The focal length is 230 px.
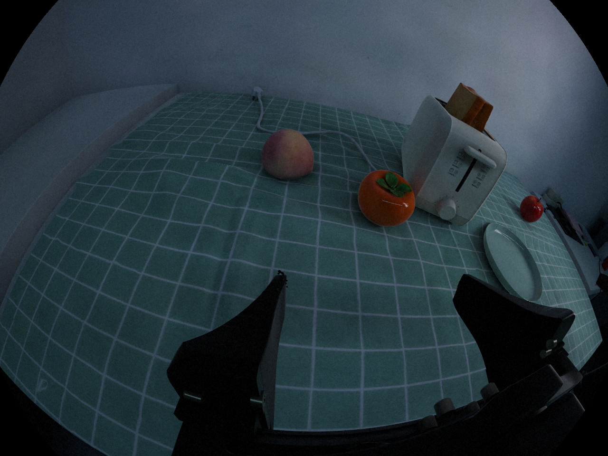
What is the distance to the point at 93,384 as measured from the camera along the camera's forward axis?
113 mm

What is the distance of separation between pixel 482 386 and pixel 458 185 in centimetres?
28.1

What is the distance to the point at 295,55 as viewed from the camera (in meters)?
0.53

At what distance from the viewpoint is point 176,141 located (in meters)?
0.36

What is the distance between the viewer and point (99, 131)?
330mm

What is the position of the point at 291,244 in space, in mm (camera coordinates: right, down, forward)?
(-14, 19, 266)

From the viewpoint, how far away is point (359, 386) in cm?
17.1

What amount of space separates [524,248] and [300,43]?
751 mm

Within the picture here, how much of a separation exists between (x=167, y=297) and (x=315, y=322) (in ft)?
0.48

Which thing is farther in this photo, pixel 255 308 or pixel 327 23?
pixel 327 23

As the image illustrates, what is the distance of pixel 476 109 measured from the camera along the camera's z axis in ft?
0.80

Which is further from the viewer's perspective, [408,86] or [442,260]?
[408,86]

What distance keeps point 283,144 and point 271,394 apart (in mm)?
284

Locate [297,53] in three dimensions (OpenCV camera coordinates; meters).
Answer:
(-0.019, -0.488, 0.520)

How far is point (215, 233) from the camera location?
0.25 meters

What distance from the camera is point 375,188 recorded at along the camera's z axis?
279 mm

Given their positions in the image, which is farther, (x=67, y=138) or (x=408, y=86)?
(x=408, y=86)
